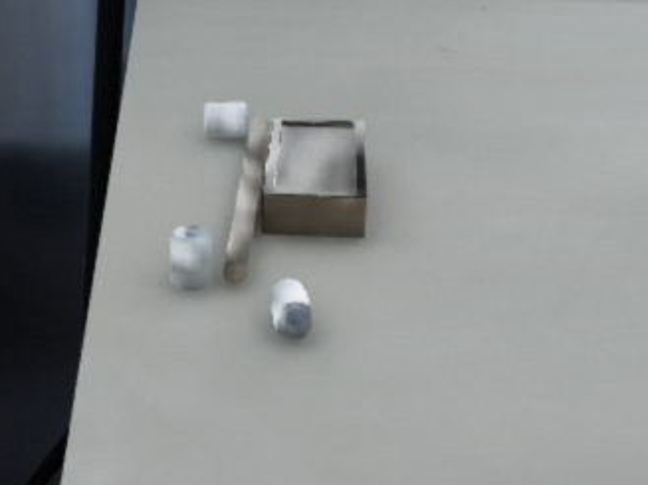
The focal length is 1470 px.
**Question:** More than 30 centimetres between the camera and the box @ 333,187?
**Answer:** Yep.

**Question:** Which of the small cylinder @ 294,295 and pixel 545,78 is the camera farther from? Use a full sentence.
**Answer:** Between the small cylinder @ 294,295 and pixel 545,78, the object deeper in the scene is pixel 545,78.

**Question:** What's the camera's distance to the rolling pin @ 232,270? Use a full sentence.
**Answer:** The camera is separated from the rolling pin @ 232,270 by 60.0 centimetres.

